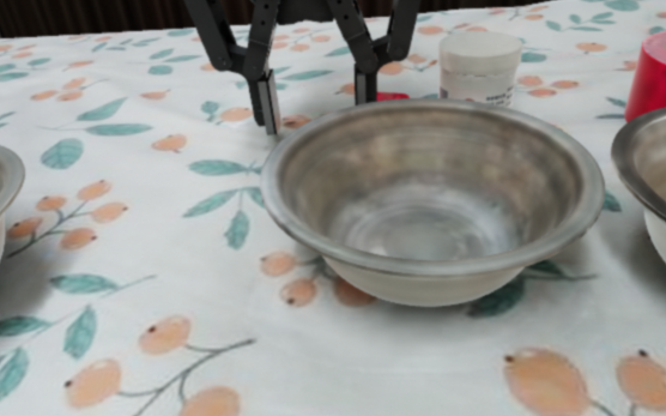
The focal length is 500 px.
is pixel (648, 134) behind pixel (464, 59) depth-wise Answer: No
Let me know the depth of the steel bowl at (478, 225). Measure in millimetres. Answer: 242 mm
Which of the two, pixel (466, 130) or pixel (274, 114), is further from the camera? Answer: Pixel (274, 114)
which one is more distant pixel (655, 222) or pixel (362, 193) Answer: Pixel (362, 193)
What's the depth to pixel (485, 175) in millimetres? Answer: 249 mm
